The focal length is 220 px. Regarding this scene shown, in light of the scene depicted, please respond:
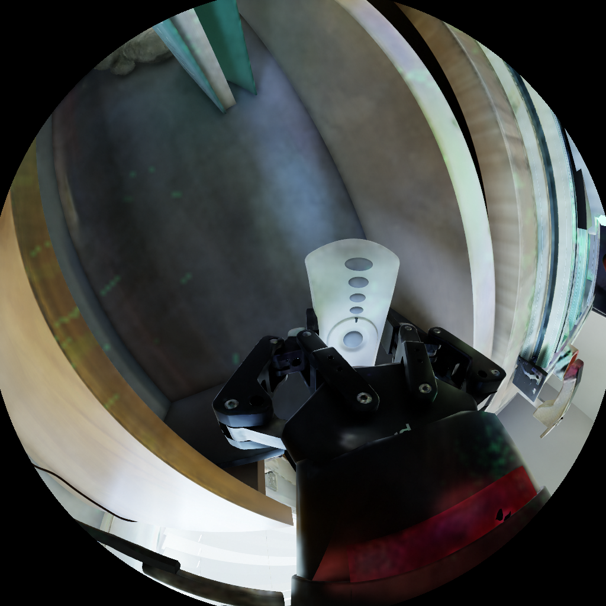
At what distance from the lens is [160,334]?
284 mm

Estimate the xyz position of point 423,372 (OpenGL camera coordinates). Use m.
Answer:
(0.050, -0.029, -0.078)

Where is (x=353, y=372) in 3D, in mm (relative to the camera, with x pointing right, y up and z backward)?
(20, -28, -83)

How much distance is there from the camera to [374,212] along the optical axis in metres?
0.224

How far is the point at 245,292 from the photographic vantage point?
0.285 meters

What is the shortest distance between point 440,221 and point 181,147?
31.3 cm

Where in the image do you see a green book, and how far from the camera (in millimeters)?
(214,83), 133 millimeters

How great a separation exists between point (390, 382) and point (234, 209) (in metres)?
0.257

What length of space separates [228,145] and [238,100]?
7.6 centimetres

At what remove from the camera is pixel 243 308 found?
0.292 meters

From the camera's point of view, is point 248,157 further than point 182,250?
No

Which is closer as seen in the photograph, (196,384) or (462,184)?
(462,184)

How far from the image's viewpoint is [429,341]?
117mm

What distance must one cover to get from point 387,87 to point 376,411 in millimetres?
194

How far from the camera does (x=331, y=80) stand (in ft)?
0.427

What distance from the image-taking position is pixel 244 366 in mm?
95

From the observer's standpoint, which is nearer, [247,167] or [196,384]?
[247,167]

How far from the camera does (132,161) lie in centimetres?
19.6
